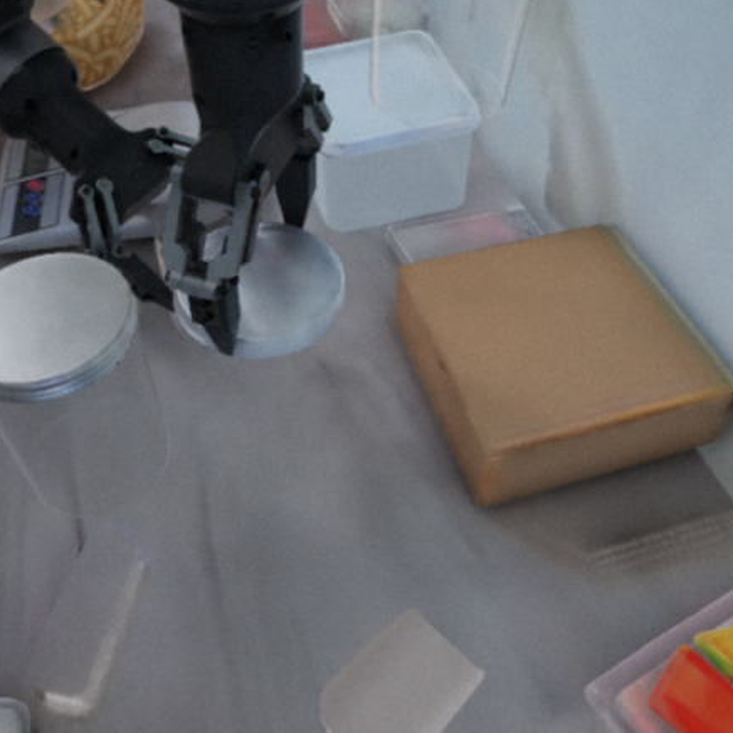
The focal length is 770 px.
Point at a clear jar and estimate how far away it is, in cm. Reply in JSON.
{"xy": [126, 451], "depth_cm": 43.5}
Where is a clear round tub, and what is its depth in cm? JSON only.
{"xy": [424, 74], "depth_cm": 51.9}
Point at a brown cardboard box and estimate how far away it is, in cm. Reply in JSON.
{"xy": [511, 363], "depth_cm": 46.7}
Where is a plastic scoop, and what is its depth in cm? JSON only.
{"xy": [392, 690], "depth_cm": 40.0}
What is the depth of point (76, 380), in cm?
37.1
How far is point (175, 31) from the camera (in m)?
0.838
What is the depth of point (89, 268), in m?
0.411
